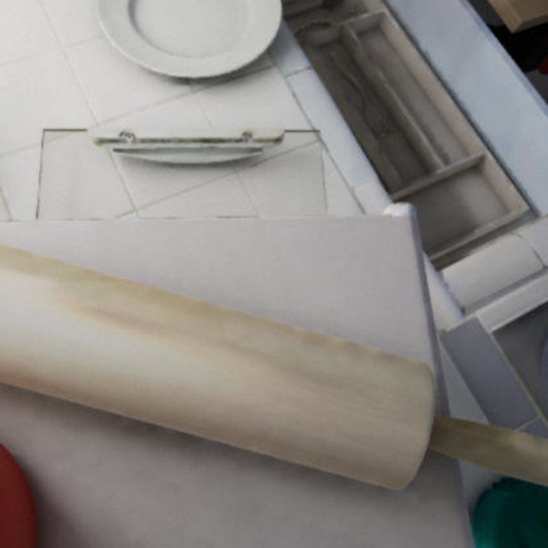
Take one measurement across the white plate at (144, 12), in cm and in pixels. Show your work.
Physical size ≈ 21.0 cm
Edges: (96, 7), (281, 7)
Apparent size = 281 - 96 = 185 px
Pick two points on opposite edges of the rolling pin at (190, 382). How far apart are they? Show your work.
Physical size ≈ 5.5 cm
Edges: (177, 430), (213, 302)
Apparent size = sqrt((213 - 177)^2 + (430 - 302)^2) = 133 px
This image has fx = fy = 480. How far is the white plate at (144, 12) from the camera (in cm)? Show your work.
Distance from the camera = focal length * physical size / apparent size = 480 * 21.0 / 185 = 54.5 cm
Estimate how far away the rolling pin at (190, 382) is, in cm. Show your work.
Distance from the camera = focal length * physical size / apparent size = 480 * 5.5 / 133 = 19.8 cm
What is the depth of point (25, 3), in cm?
56.2
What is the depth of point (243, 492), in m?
0.231
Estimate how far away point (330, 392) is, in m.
0.194
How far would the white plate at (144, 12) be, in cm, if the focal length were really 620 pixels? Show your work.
Distance from the camera = focal length * physical size / apparent size = 620 * 21.0 / 185 = 70.4 cm
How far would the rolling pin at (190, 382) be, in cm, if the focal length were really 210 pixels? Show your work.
Distance from the camera = focal length * physical size / apparent size = 210 * 5.5 / 133 = 8.7 cm
